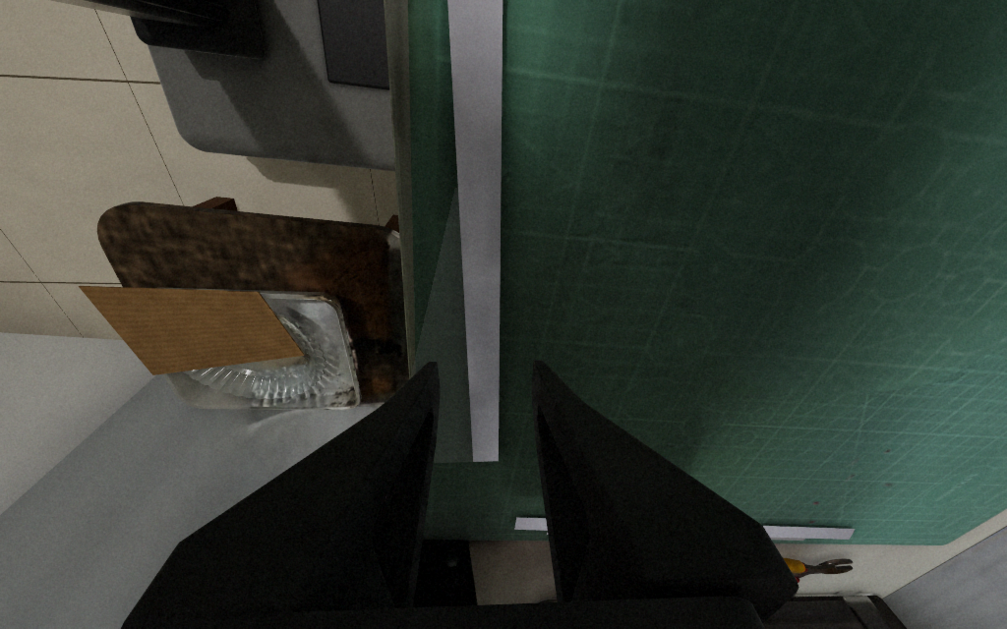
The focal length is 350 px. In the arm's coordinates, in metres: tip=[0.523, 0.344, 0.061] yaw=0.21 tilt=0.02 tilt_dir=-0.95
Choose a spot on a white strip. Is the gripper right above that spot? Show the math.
White strip: at (462, 301)
Going straight down, the gripper lands at: (485, 315)
Gap right in the picture ~ -0.010 m
Gap up in the picture ~ 0.007 m
Picture right, in the arm's axes = (cos(yaw), sin(yaw)) = (cos(0.21), sin(0.21)) = (0.978, 0.208)
Picture up, in the arm's axes = (-sin(yaw), cos(yaw)) = (-0.208, 0.978)
Move = gap right * picture right + gap up * picture up = -0.010 * (0.978, 0.208) + 0.007 * (-0.208, 0.978) = (-0.011, 0.005) m
Goal = tip + move = (0.523, 0.344) + (-0.011, 0.005) = (0.512, 0.349) m
Length of the move = sqrt((-0.011)**2 + 0.005**2) = 0.012 m
Lined up (within 0.02 m)? 0.012 < 0.02, so yes
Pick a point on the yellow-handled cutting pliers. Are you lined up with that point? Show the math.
Yellow-handled cutting pliers: at (801, 567)
Going straight down, the gripper lands at: (485, 315)
Gap right in the picture ~ 0.268 m
Gap up in the picture ~ -0.262 m
Picture right, in the arm's axes = (cos(yaw), sin(yaw)) = (cos(0.21), sin(0.21)) = (0.978, 0.208)
Picture up, in the arm's axes = (-sin(yaw), cos(yaw)) = (-0.208, 0.978)
Move = gap right * picture right + gap up * picture up = 0.268 * (0.978, 0.208) + (-0.262) * (-0.208, 0.978) = (0.317, -0.200) m
Goal = tip + move = (0.523, 0.344) + (0.317, -0.200) = (0.840, 0.144) m
Length of the move = sqrt(0.317**2 + (-0.200)**2) = 0.375 m
Lined up (within 0.02 m)? 0.375 >= 0.02, so no
